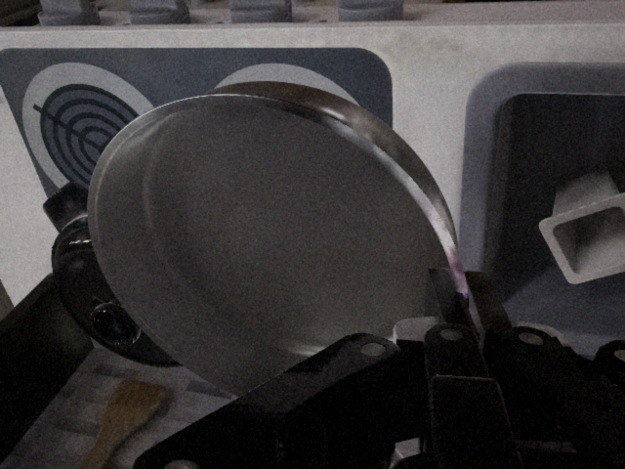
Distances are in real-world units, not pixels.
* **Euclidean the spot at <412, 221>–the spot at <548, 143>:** 23.5 centimeters.
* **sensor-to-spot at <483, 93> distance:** 29.0 centimeters.
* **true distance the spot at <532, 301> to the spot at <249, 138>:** 27.7 centimeters.
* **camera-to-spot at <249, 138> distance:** 17.6 centimeters.
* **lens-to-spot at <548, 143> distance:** 36.8 centimeters.
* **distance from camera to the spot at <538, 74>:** 27.7 centimeters.
